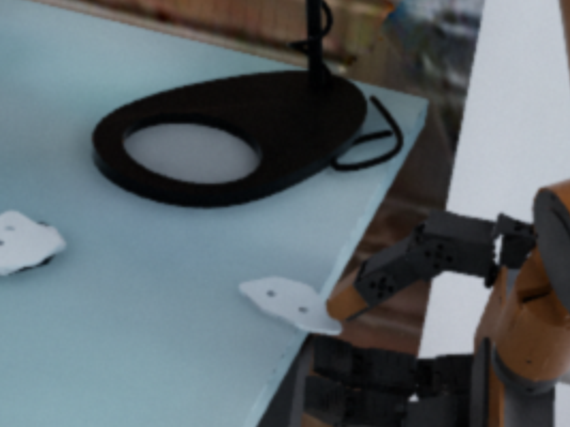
Between the surface at (526, 338) and the black desk lamp near (261, 148), how much farther out is the latter in meters? Return JSON. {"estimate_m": 0.38}
Between the surface at (492, 366) and the surface at (336, 124), how much farther out is the latter in meters? Return JSON. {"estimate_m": 0.32}
please estimate depth for the surface at (340, 419)
Answer in meters. Return JSON. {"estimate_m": 1.42}
Distance from camera to the surface at (370, 400): does it exceed 3.5 meters? Return JSON. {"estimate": false}
Is the surface at (564, 188) or the surface at (208, 90) the nearer one? Return JSON. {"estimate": "surface at (564, 188)"}
